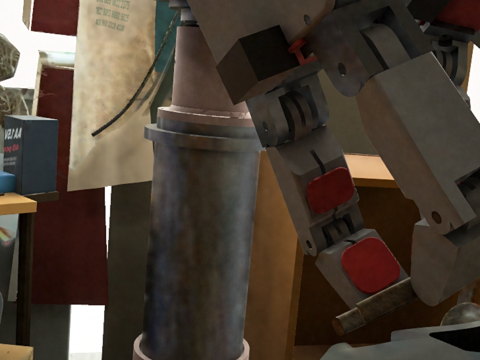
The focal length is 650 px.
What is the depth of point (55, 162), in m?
1.280
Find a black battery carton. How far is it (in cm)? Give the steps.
Position in the image: (37, 166)
Opposite edges: (29, 194), (31, 115)
Size in pixels = sqrt((31 - 29)**2 + (194 - 115)**2) = 79 px
Physical size ~ 15.4 cm
Depth = focal length * physical size / size in pixels = 650 * 15.4 / 79 = 126.7 cm
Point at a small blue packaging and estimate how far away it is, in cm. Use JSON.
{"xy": [8, 180], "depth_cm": 122.6}
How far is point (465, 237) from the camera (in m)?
0.277
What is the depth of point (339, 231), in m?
0.399
